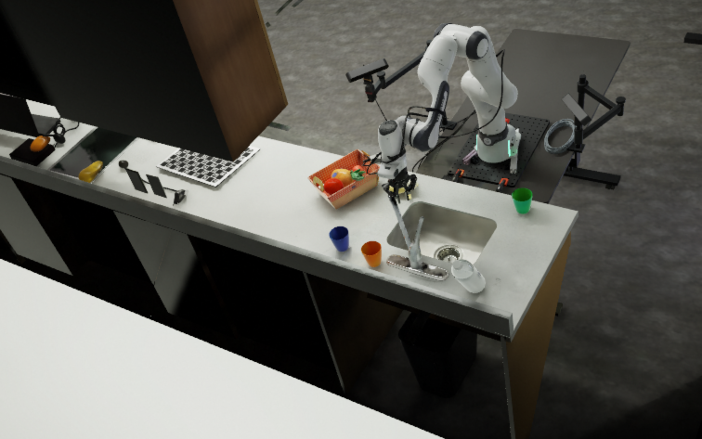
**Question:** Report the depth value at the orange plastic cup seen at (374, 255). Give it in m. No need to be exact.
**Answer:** 3.1

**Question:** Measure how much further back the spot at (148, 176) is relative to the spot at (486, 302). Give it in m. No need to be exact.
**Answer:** 0.4

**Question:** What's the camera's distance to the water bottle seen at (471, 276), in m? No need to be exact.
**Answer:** 2.7

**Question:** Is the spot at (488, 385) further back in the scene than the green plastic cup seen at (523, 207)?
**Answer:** yes

